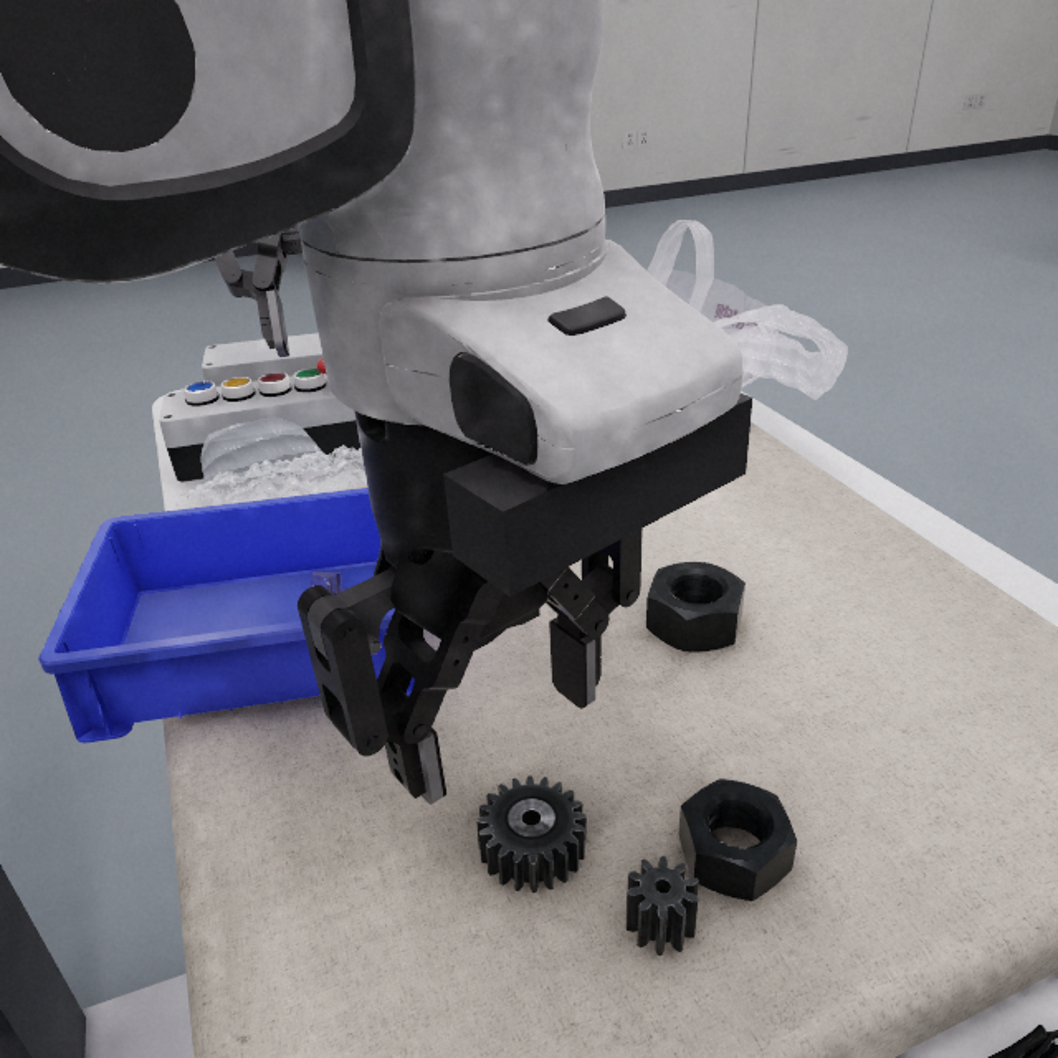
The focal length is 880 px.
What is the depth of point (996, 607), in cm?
55.3
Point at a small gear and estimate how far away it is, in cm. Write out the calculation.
Pixel: (662, 921)
Edge pixels: (626, 905), (697, 905)
Size in pixels = 697 - 626 = 71 px
Actual size ≈ 2.9 cm
Distance from the camera = focal length * actual size / size in pixels = 880 * 2.9 / 71 = 35.9 cm
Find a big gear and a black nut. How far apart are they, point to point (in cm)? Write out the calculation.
Big gear: at (533, 825), depth ≈ 40.0 cm
Black nut: at (748, 875), depth ≈ 37.5 cm
Gap in the image plane ≈ 9.3 cm
Depth gap = 40.0 - 37.5 = 2.5 cm
Distance = sqrt(gap in the image plane^2 + depth gap^2) = sqrt(9.3^2 + 2.5^2) = 9.6 cm
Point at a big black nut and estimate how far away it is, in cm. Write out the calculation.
Pixel: (713, 597)
Edge pixels: (646, 607), (742, 607)
Size in pixels = 742 - 646 = 96 px
Actual size ≈ 5.6 cm
Distance from the camera = focal length * actual size / size in pixels = 880 * 5.6 / 96 = 51.3 cm
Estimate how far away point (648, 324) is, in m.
0.226
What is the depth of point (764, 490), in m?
0.688
